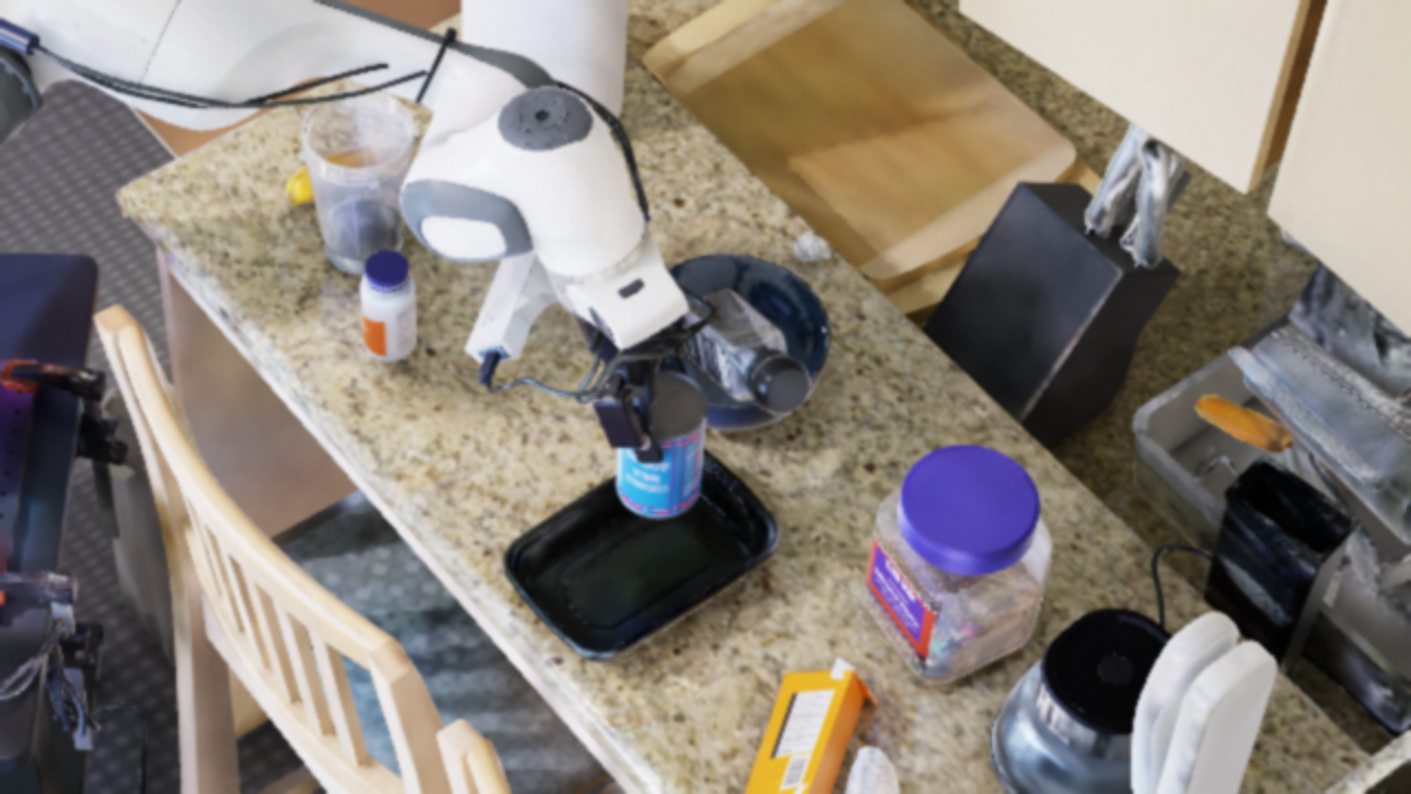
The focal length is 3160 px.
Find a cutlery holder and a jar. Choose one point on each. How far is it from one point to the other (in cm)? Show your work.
Cutlery holder: pixel (1268, 532), depth ≈ 267.4 cm
Jar: pixel (938, 620), depth ≈ 258.9 cm
Offset across the image ≈ 29.4 cm
Depth offset = 267.4 − 258.9 = 8.5 cm
Straight-line distance = √(offset across the image² + depth offset²) = √(29.4² + 8.5²) = 30.6 cm
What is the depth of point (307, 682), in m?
2.800
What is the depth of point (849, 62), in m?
3.228
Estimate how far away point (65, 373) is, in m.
3.058
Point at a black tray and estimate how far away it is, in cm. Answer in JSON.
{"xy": [638, 594], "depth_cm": 270.5}
